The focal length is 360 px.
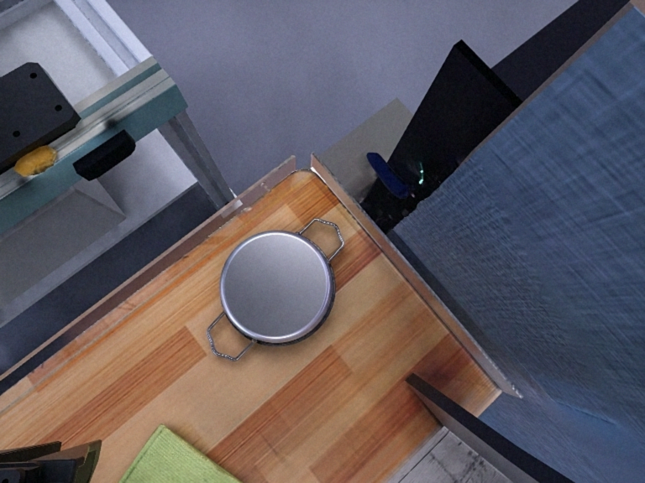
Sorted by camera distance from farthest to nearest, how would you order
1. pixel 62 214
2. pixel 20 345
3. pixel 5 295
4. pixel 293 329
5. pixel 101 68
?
pixel 20 345
pixel 5 295
pixel 62 214
pixel 101 68
pixel 293 329

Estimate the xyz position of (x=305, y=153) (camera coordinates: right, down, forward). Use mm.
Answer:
(-43, -218, 892)

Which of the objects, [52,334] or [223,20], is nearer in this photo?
[52,334]

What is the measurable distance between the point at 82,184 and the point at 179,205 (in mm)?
306

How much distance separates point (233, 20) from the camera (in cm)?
95.6

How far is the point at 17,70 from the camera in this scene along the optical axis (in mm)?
318

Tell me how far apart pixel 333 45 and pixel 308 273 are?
87.3cm

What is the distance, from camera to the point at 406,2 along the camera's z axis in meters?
1.00

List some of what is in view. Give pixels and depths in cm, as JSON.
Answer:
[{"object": "silver metal pot", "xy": [259, 282], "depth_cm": 27.8}]

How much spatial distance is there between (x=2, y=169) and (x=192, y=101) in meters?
0.66

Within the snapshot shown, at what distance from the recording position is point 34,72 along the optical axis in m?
0.32

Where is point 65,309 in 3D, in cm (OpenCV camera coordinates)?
(-56.2, 15.0, 78.6)

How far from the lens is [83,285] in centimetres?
79.8

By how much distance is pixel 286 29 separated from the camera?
960 mm

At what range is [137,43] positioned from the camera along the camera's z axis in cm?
34.8

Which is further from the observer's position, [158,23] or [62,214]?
[158,23]

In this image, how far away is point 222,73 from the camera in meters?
0.92

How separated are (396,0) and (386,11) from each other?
4.8 cm
